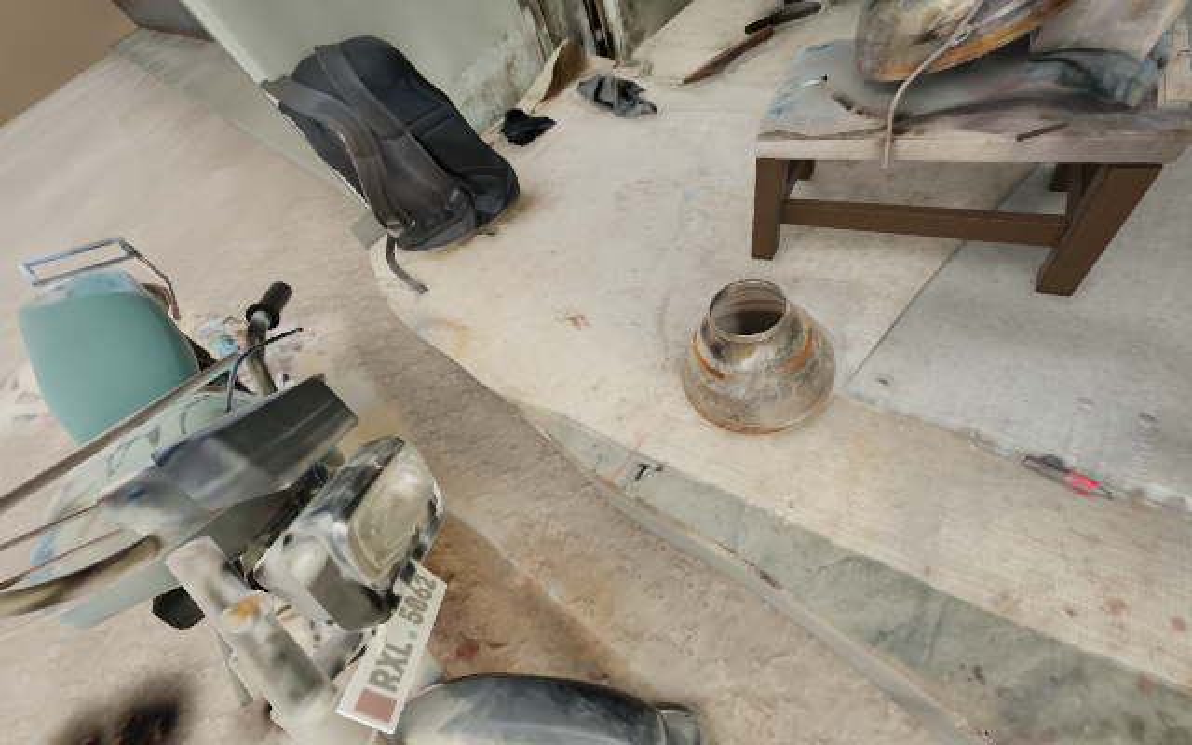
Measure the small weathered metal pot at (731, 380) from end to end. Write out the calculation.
Actual size: about 23.3 cm
Edges: (696, 322), (821, 406)
Size in pixels = sqrt((821 - 696)^2 + (406 - 322)^2) = 151 px
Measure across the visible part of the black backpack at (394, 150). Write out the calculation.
Actual size: about 33.8 cm
Edges: (350, 182), (456, 106)
Size in pixels = sqrt((456 - 350)^2 + (182 - 106)^2) = 130 px
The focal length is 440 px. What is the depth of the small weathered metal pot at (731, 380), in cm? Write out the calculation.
Distance = focal length * actual size / size in pixels = 440 * 23.3 / 151 = 67.9 cm
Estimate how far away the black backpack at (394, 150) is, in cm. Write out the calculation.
Distance = focal length * actual size / size in pixels = 440 * 33.8 / 130 = 114.4 cm
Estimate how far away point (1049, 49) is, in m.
0.547
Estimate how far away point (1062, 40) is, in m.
0.535
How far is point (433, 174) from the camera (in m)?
1.062
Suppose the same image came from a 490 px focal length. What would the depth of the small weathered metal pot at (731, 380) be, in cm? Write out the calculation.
Distance = focal length * actual size / size in pixels = 490 * 23.3 / 151 = 75.6 cm
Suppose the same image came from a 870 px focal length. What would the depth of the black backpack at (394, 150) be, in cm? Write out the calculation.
Distance = focal length * actual size / size in pixels = 870 * 33.8 / 130 = 226.2 cm
